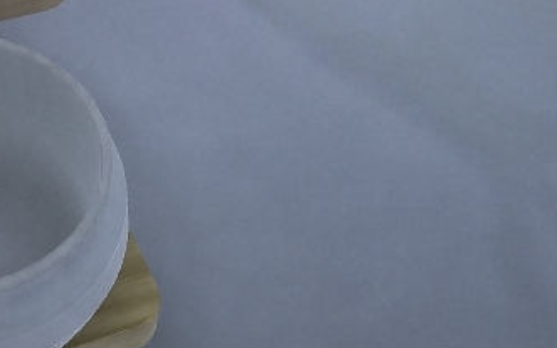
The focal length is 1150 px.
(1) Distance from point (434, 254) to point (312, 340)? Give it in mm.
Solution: Approximately 44mm
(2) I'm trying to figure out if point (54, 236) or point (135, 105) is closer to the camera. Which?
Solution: Point (54, 236)
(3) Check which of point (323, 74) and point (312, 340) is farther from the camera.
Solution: Point (323, 74)
